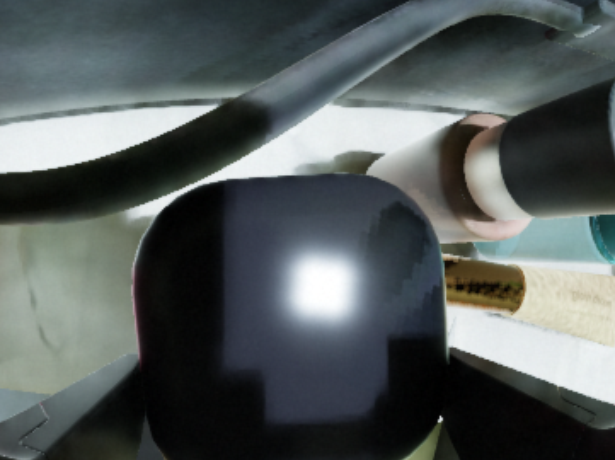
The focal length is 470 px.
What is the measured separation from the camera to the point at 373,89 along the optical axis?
0.555ft

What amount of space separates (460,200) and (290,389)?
0.070m

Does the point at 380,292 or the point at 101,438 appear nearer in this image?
the point at 101,438

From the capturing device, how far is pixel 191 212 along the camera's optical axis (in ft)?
0.289

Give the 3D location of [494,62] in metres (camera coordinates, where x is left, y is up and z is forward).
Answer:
(-0.061, 0.054, 0.139)

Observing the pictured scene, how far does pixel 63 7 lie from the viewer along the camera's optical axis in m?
0.086

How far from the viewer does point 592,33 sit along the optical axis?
10.6cm

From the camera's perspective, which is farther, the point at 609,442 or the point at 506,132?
the point at 506,132

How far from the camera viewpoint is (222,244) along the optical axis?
8.9 centimetres

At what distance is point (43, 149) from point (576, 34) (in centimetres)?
18.0

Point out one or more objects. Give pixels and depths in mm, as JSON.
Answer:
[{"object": "black cushion case", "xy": [251, 283], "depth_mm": 89}, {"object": "tube", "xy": [559, 295], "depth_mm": 188}]

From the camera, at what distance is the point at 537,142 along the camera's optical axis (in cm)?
9.5

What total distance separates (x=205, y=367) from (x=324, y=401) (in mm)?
25

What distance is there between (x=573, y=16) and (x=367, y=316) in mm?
91

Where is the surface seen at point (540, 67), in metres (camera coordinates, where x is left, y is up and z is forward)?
(-0.078, 0.054, 0.139)

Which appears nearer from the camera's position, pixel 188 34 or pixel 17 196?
pixel 17 196

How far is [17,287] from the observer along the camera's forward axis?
0.152 metres

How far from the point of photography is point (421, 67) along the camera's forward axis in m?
0.146
